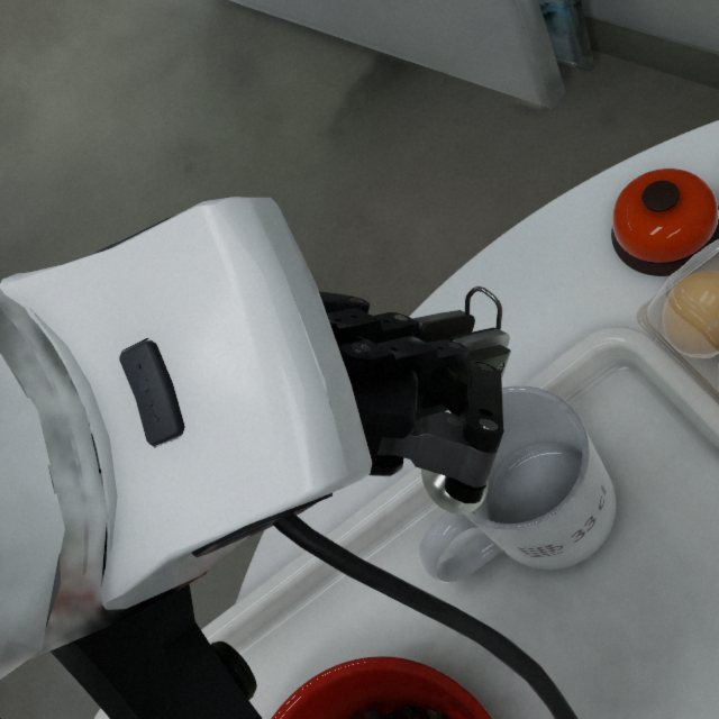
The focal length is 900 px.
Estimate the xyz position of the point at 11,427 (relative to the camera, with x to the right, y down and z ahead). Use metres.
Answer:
(-0.068, 0.013, 0.175)

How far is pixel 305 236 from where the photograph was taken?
1712mm

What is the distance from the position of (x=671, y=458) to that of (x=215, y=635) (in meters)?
0.31

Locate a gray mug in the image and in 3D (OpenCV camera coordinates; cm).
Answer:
[545, 465], at (11.6, 6.6, 56.2)

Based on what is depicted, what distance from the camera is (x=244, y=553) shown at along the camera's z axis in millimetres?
1474

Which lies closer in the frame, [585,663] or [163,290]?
[163,290]

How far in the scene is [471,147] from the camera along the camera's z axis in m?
1.64

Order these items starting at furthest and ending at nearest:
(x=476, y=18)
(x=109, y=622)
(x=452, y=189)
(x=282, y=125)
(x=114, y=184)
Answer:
1. (x=114, y=184)
2. (x=282, y=125)
3. (x=452, y=189)
4. (x=476, y=18)
5. (x=109, y=622)

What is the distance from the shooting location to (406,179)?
167.3 cm

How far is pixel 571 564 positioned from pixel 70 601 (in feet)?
1.31

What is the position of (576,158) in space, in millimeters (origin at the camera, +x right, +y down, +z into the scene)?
(373, -344, 1543)

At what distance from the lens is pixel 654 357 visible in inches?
21.50

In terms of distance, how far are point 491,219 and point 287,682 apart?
111.6 centimetres

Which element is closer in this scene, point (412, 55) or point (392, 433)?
point (392, 433)

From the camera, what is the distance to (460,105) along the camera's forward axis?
5.570ft

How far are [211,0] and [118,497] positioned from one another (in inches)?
85.28

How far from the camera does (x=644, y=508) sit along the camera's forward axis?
0.53 metres

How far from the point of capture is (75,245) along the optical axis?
1.96 metres
